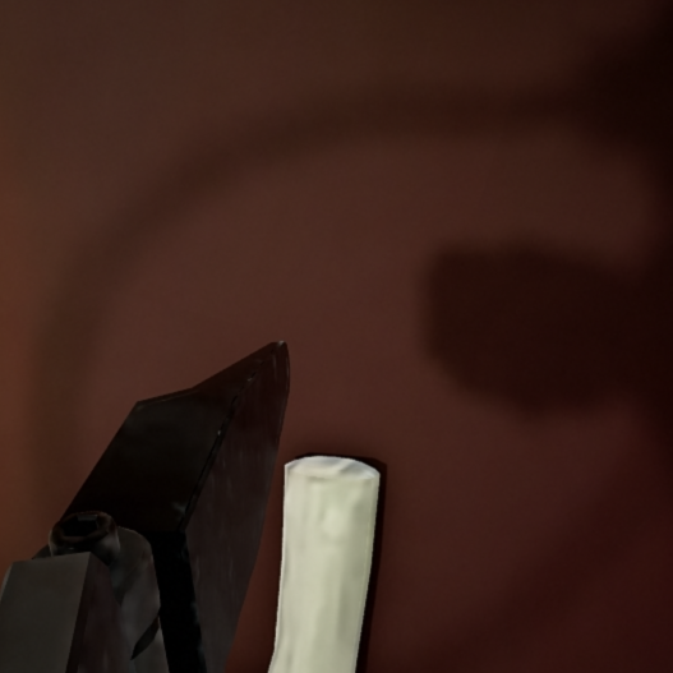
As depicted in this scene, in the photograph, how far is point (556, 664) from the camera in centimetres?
26.1

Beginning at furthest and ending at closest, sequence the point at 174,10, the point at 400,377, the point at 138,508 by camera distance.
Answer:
the point at 400,377, the point at 174,10, the point at 138,508

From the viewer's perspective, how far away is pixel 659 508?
0.24 metres

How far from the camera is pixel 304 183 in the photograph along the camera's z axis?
0.22 metres

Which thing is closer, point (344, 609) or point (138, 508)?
point (138, 508)

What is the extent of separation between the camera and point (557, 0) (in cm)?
20.5

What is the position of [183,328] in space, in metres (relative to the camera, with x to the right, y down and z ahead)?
(-0.040, -0.002, 0.240)

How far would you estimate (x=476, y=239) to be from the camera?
22.4cm

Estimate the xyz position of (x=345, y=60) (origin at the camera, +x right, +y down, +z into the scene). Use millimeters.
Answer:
(2, -64, 214)

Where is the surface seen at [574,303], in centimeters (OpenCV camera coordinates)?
(5.9, -0.8, 22.7)

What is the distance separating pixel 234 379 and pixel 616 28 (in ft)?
0.47

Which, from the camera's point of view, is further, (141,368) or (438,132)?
(141,368)

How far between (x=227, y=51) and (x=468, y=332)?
0.296ft

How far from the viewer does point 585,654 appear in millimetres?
259

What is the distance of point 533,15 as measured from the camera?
0.21 m

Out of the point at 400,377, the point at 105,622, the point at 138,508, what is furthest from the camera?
the point at 400,377

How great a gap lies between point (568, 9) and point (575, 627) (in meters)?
0.17

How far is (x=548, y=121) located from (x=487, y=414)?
0.08 meters

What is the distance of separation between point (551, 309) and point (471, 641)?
10.1 centimetres

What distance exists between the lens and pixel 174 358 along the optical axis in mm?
242

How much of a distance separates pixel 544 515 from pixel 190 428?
0.17 meters

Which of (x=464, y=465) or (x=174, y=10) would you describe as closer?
(x=174, y=10)

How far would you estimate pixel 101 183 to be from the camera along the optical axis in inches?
9.03
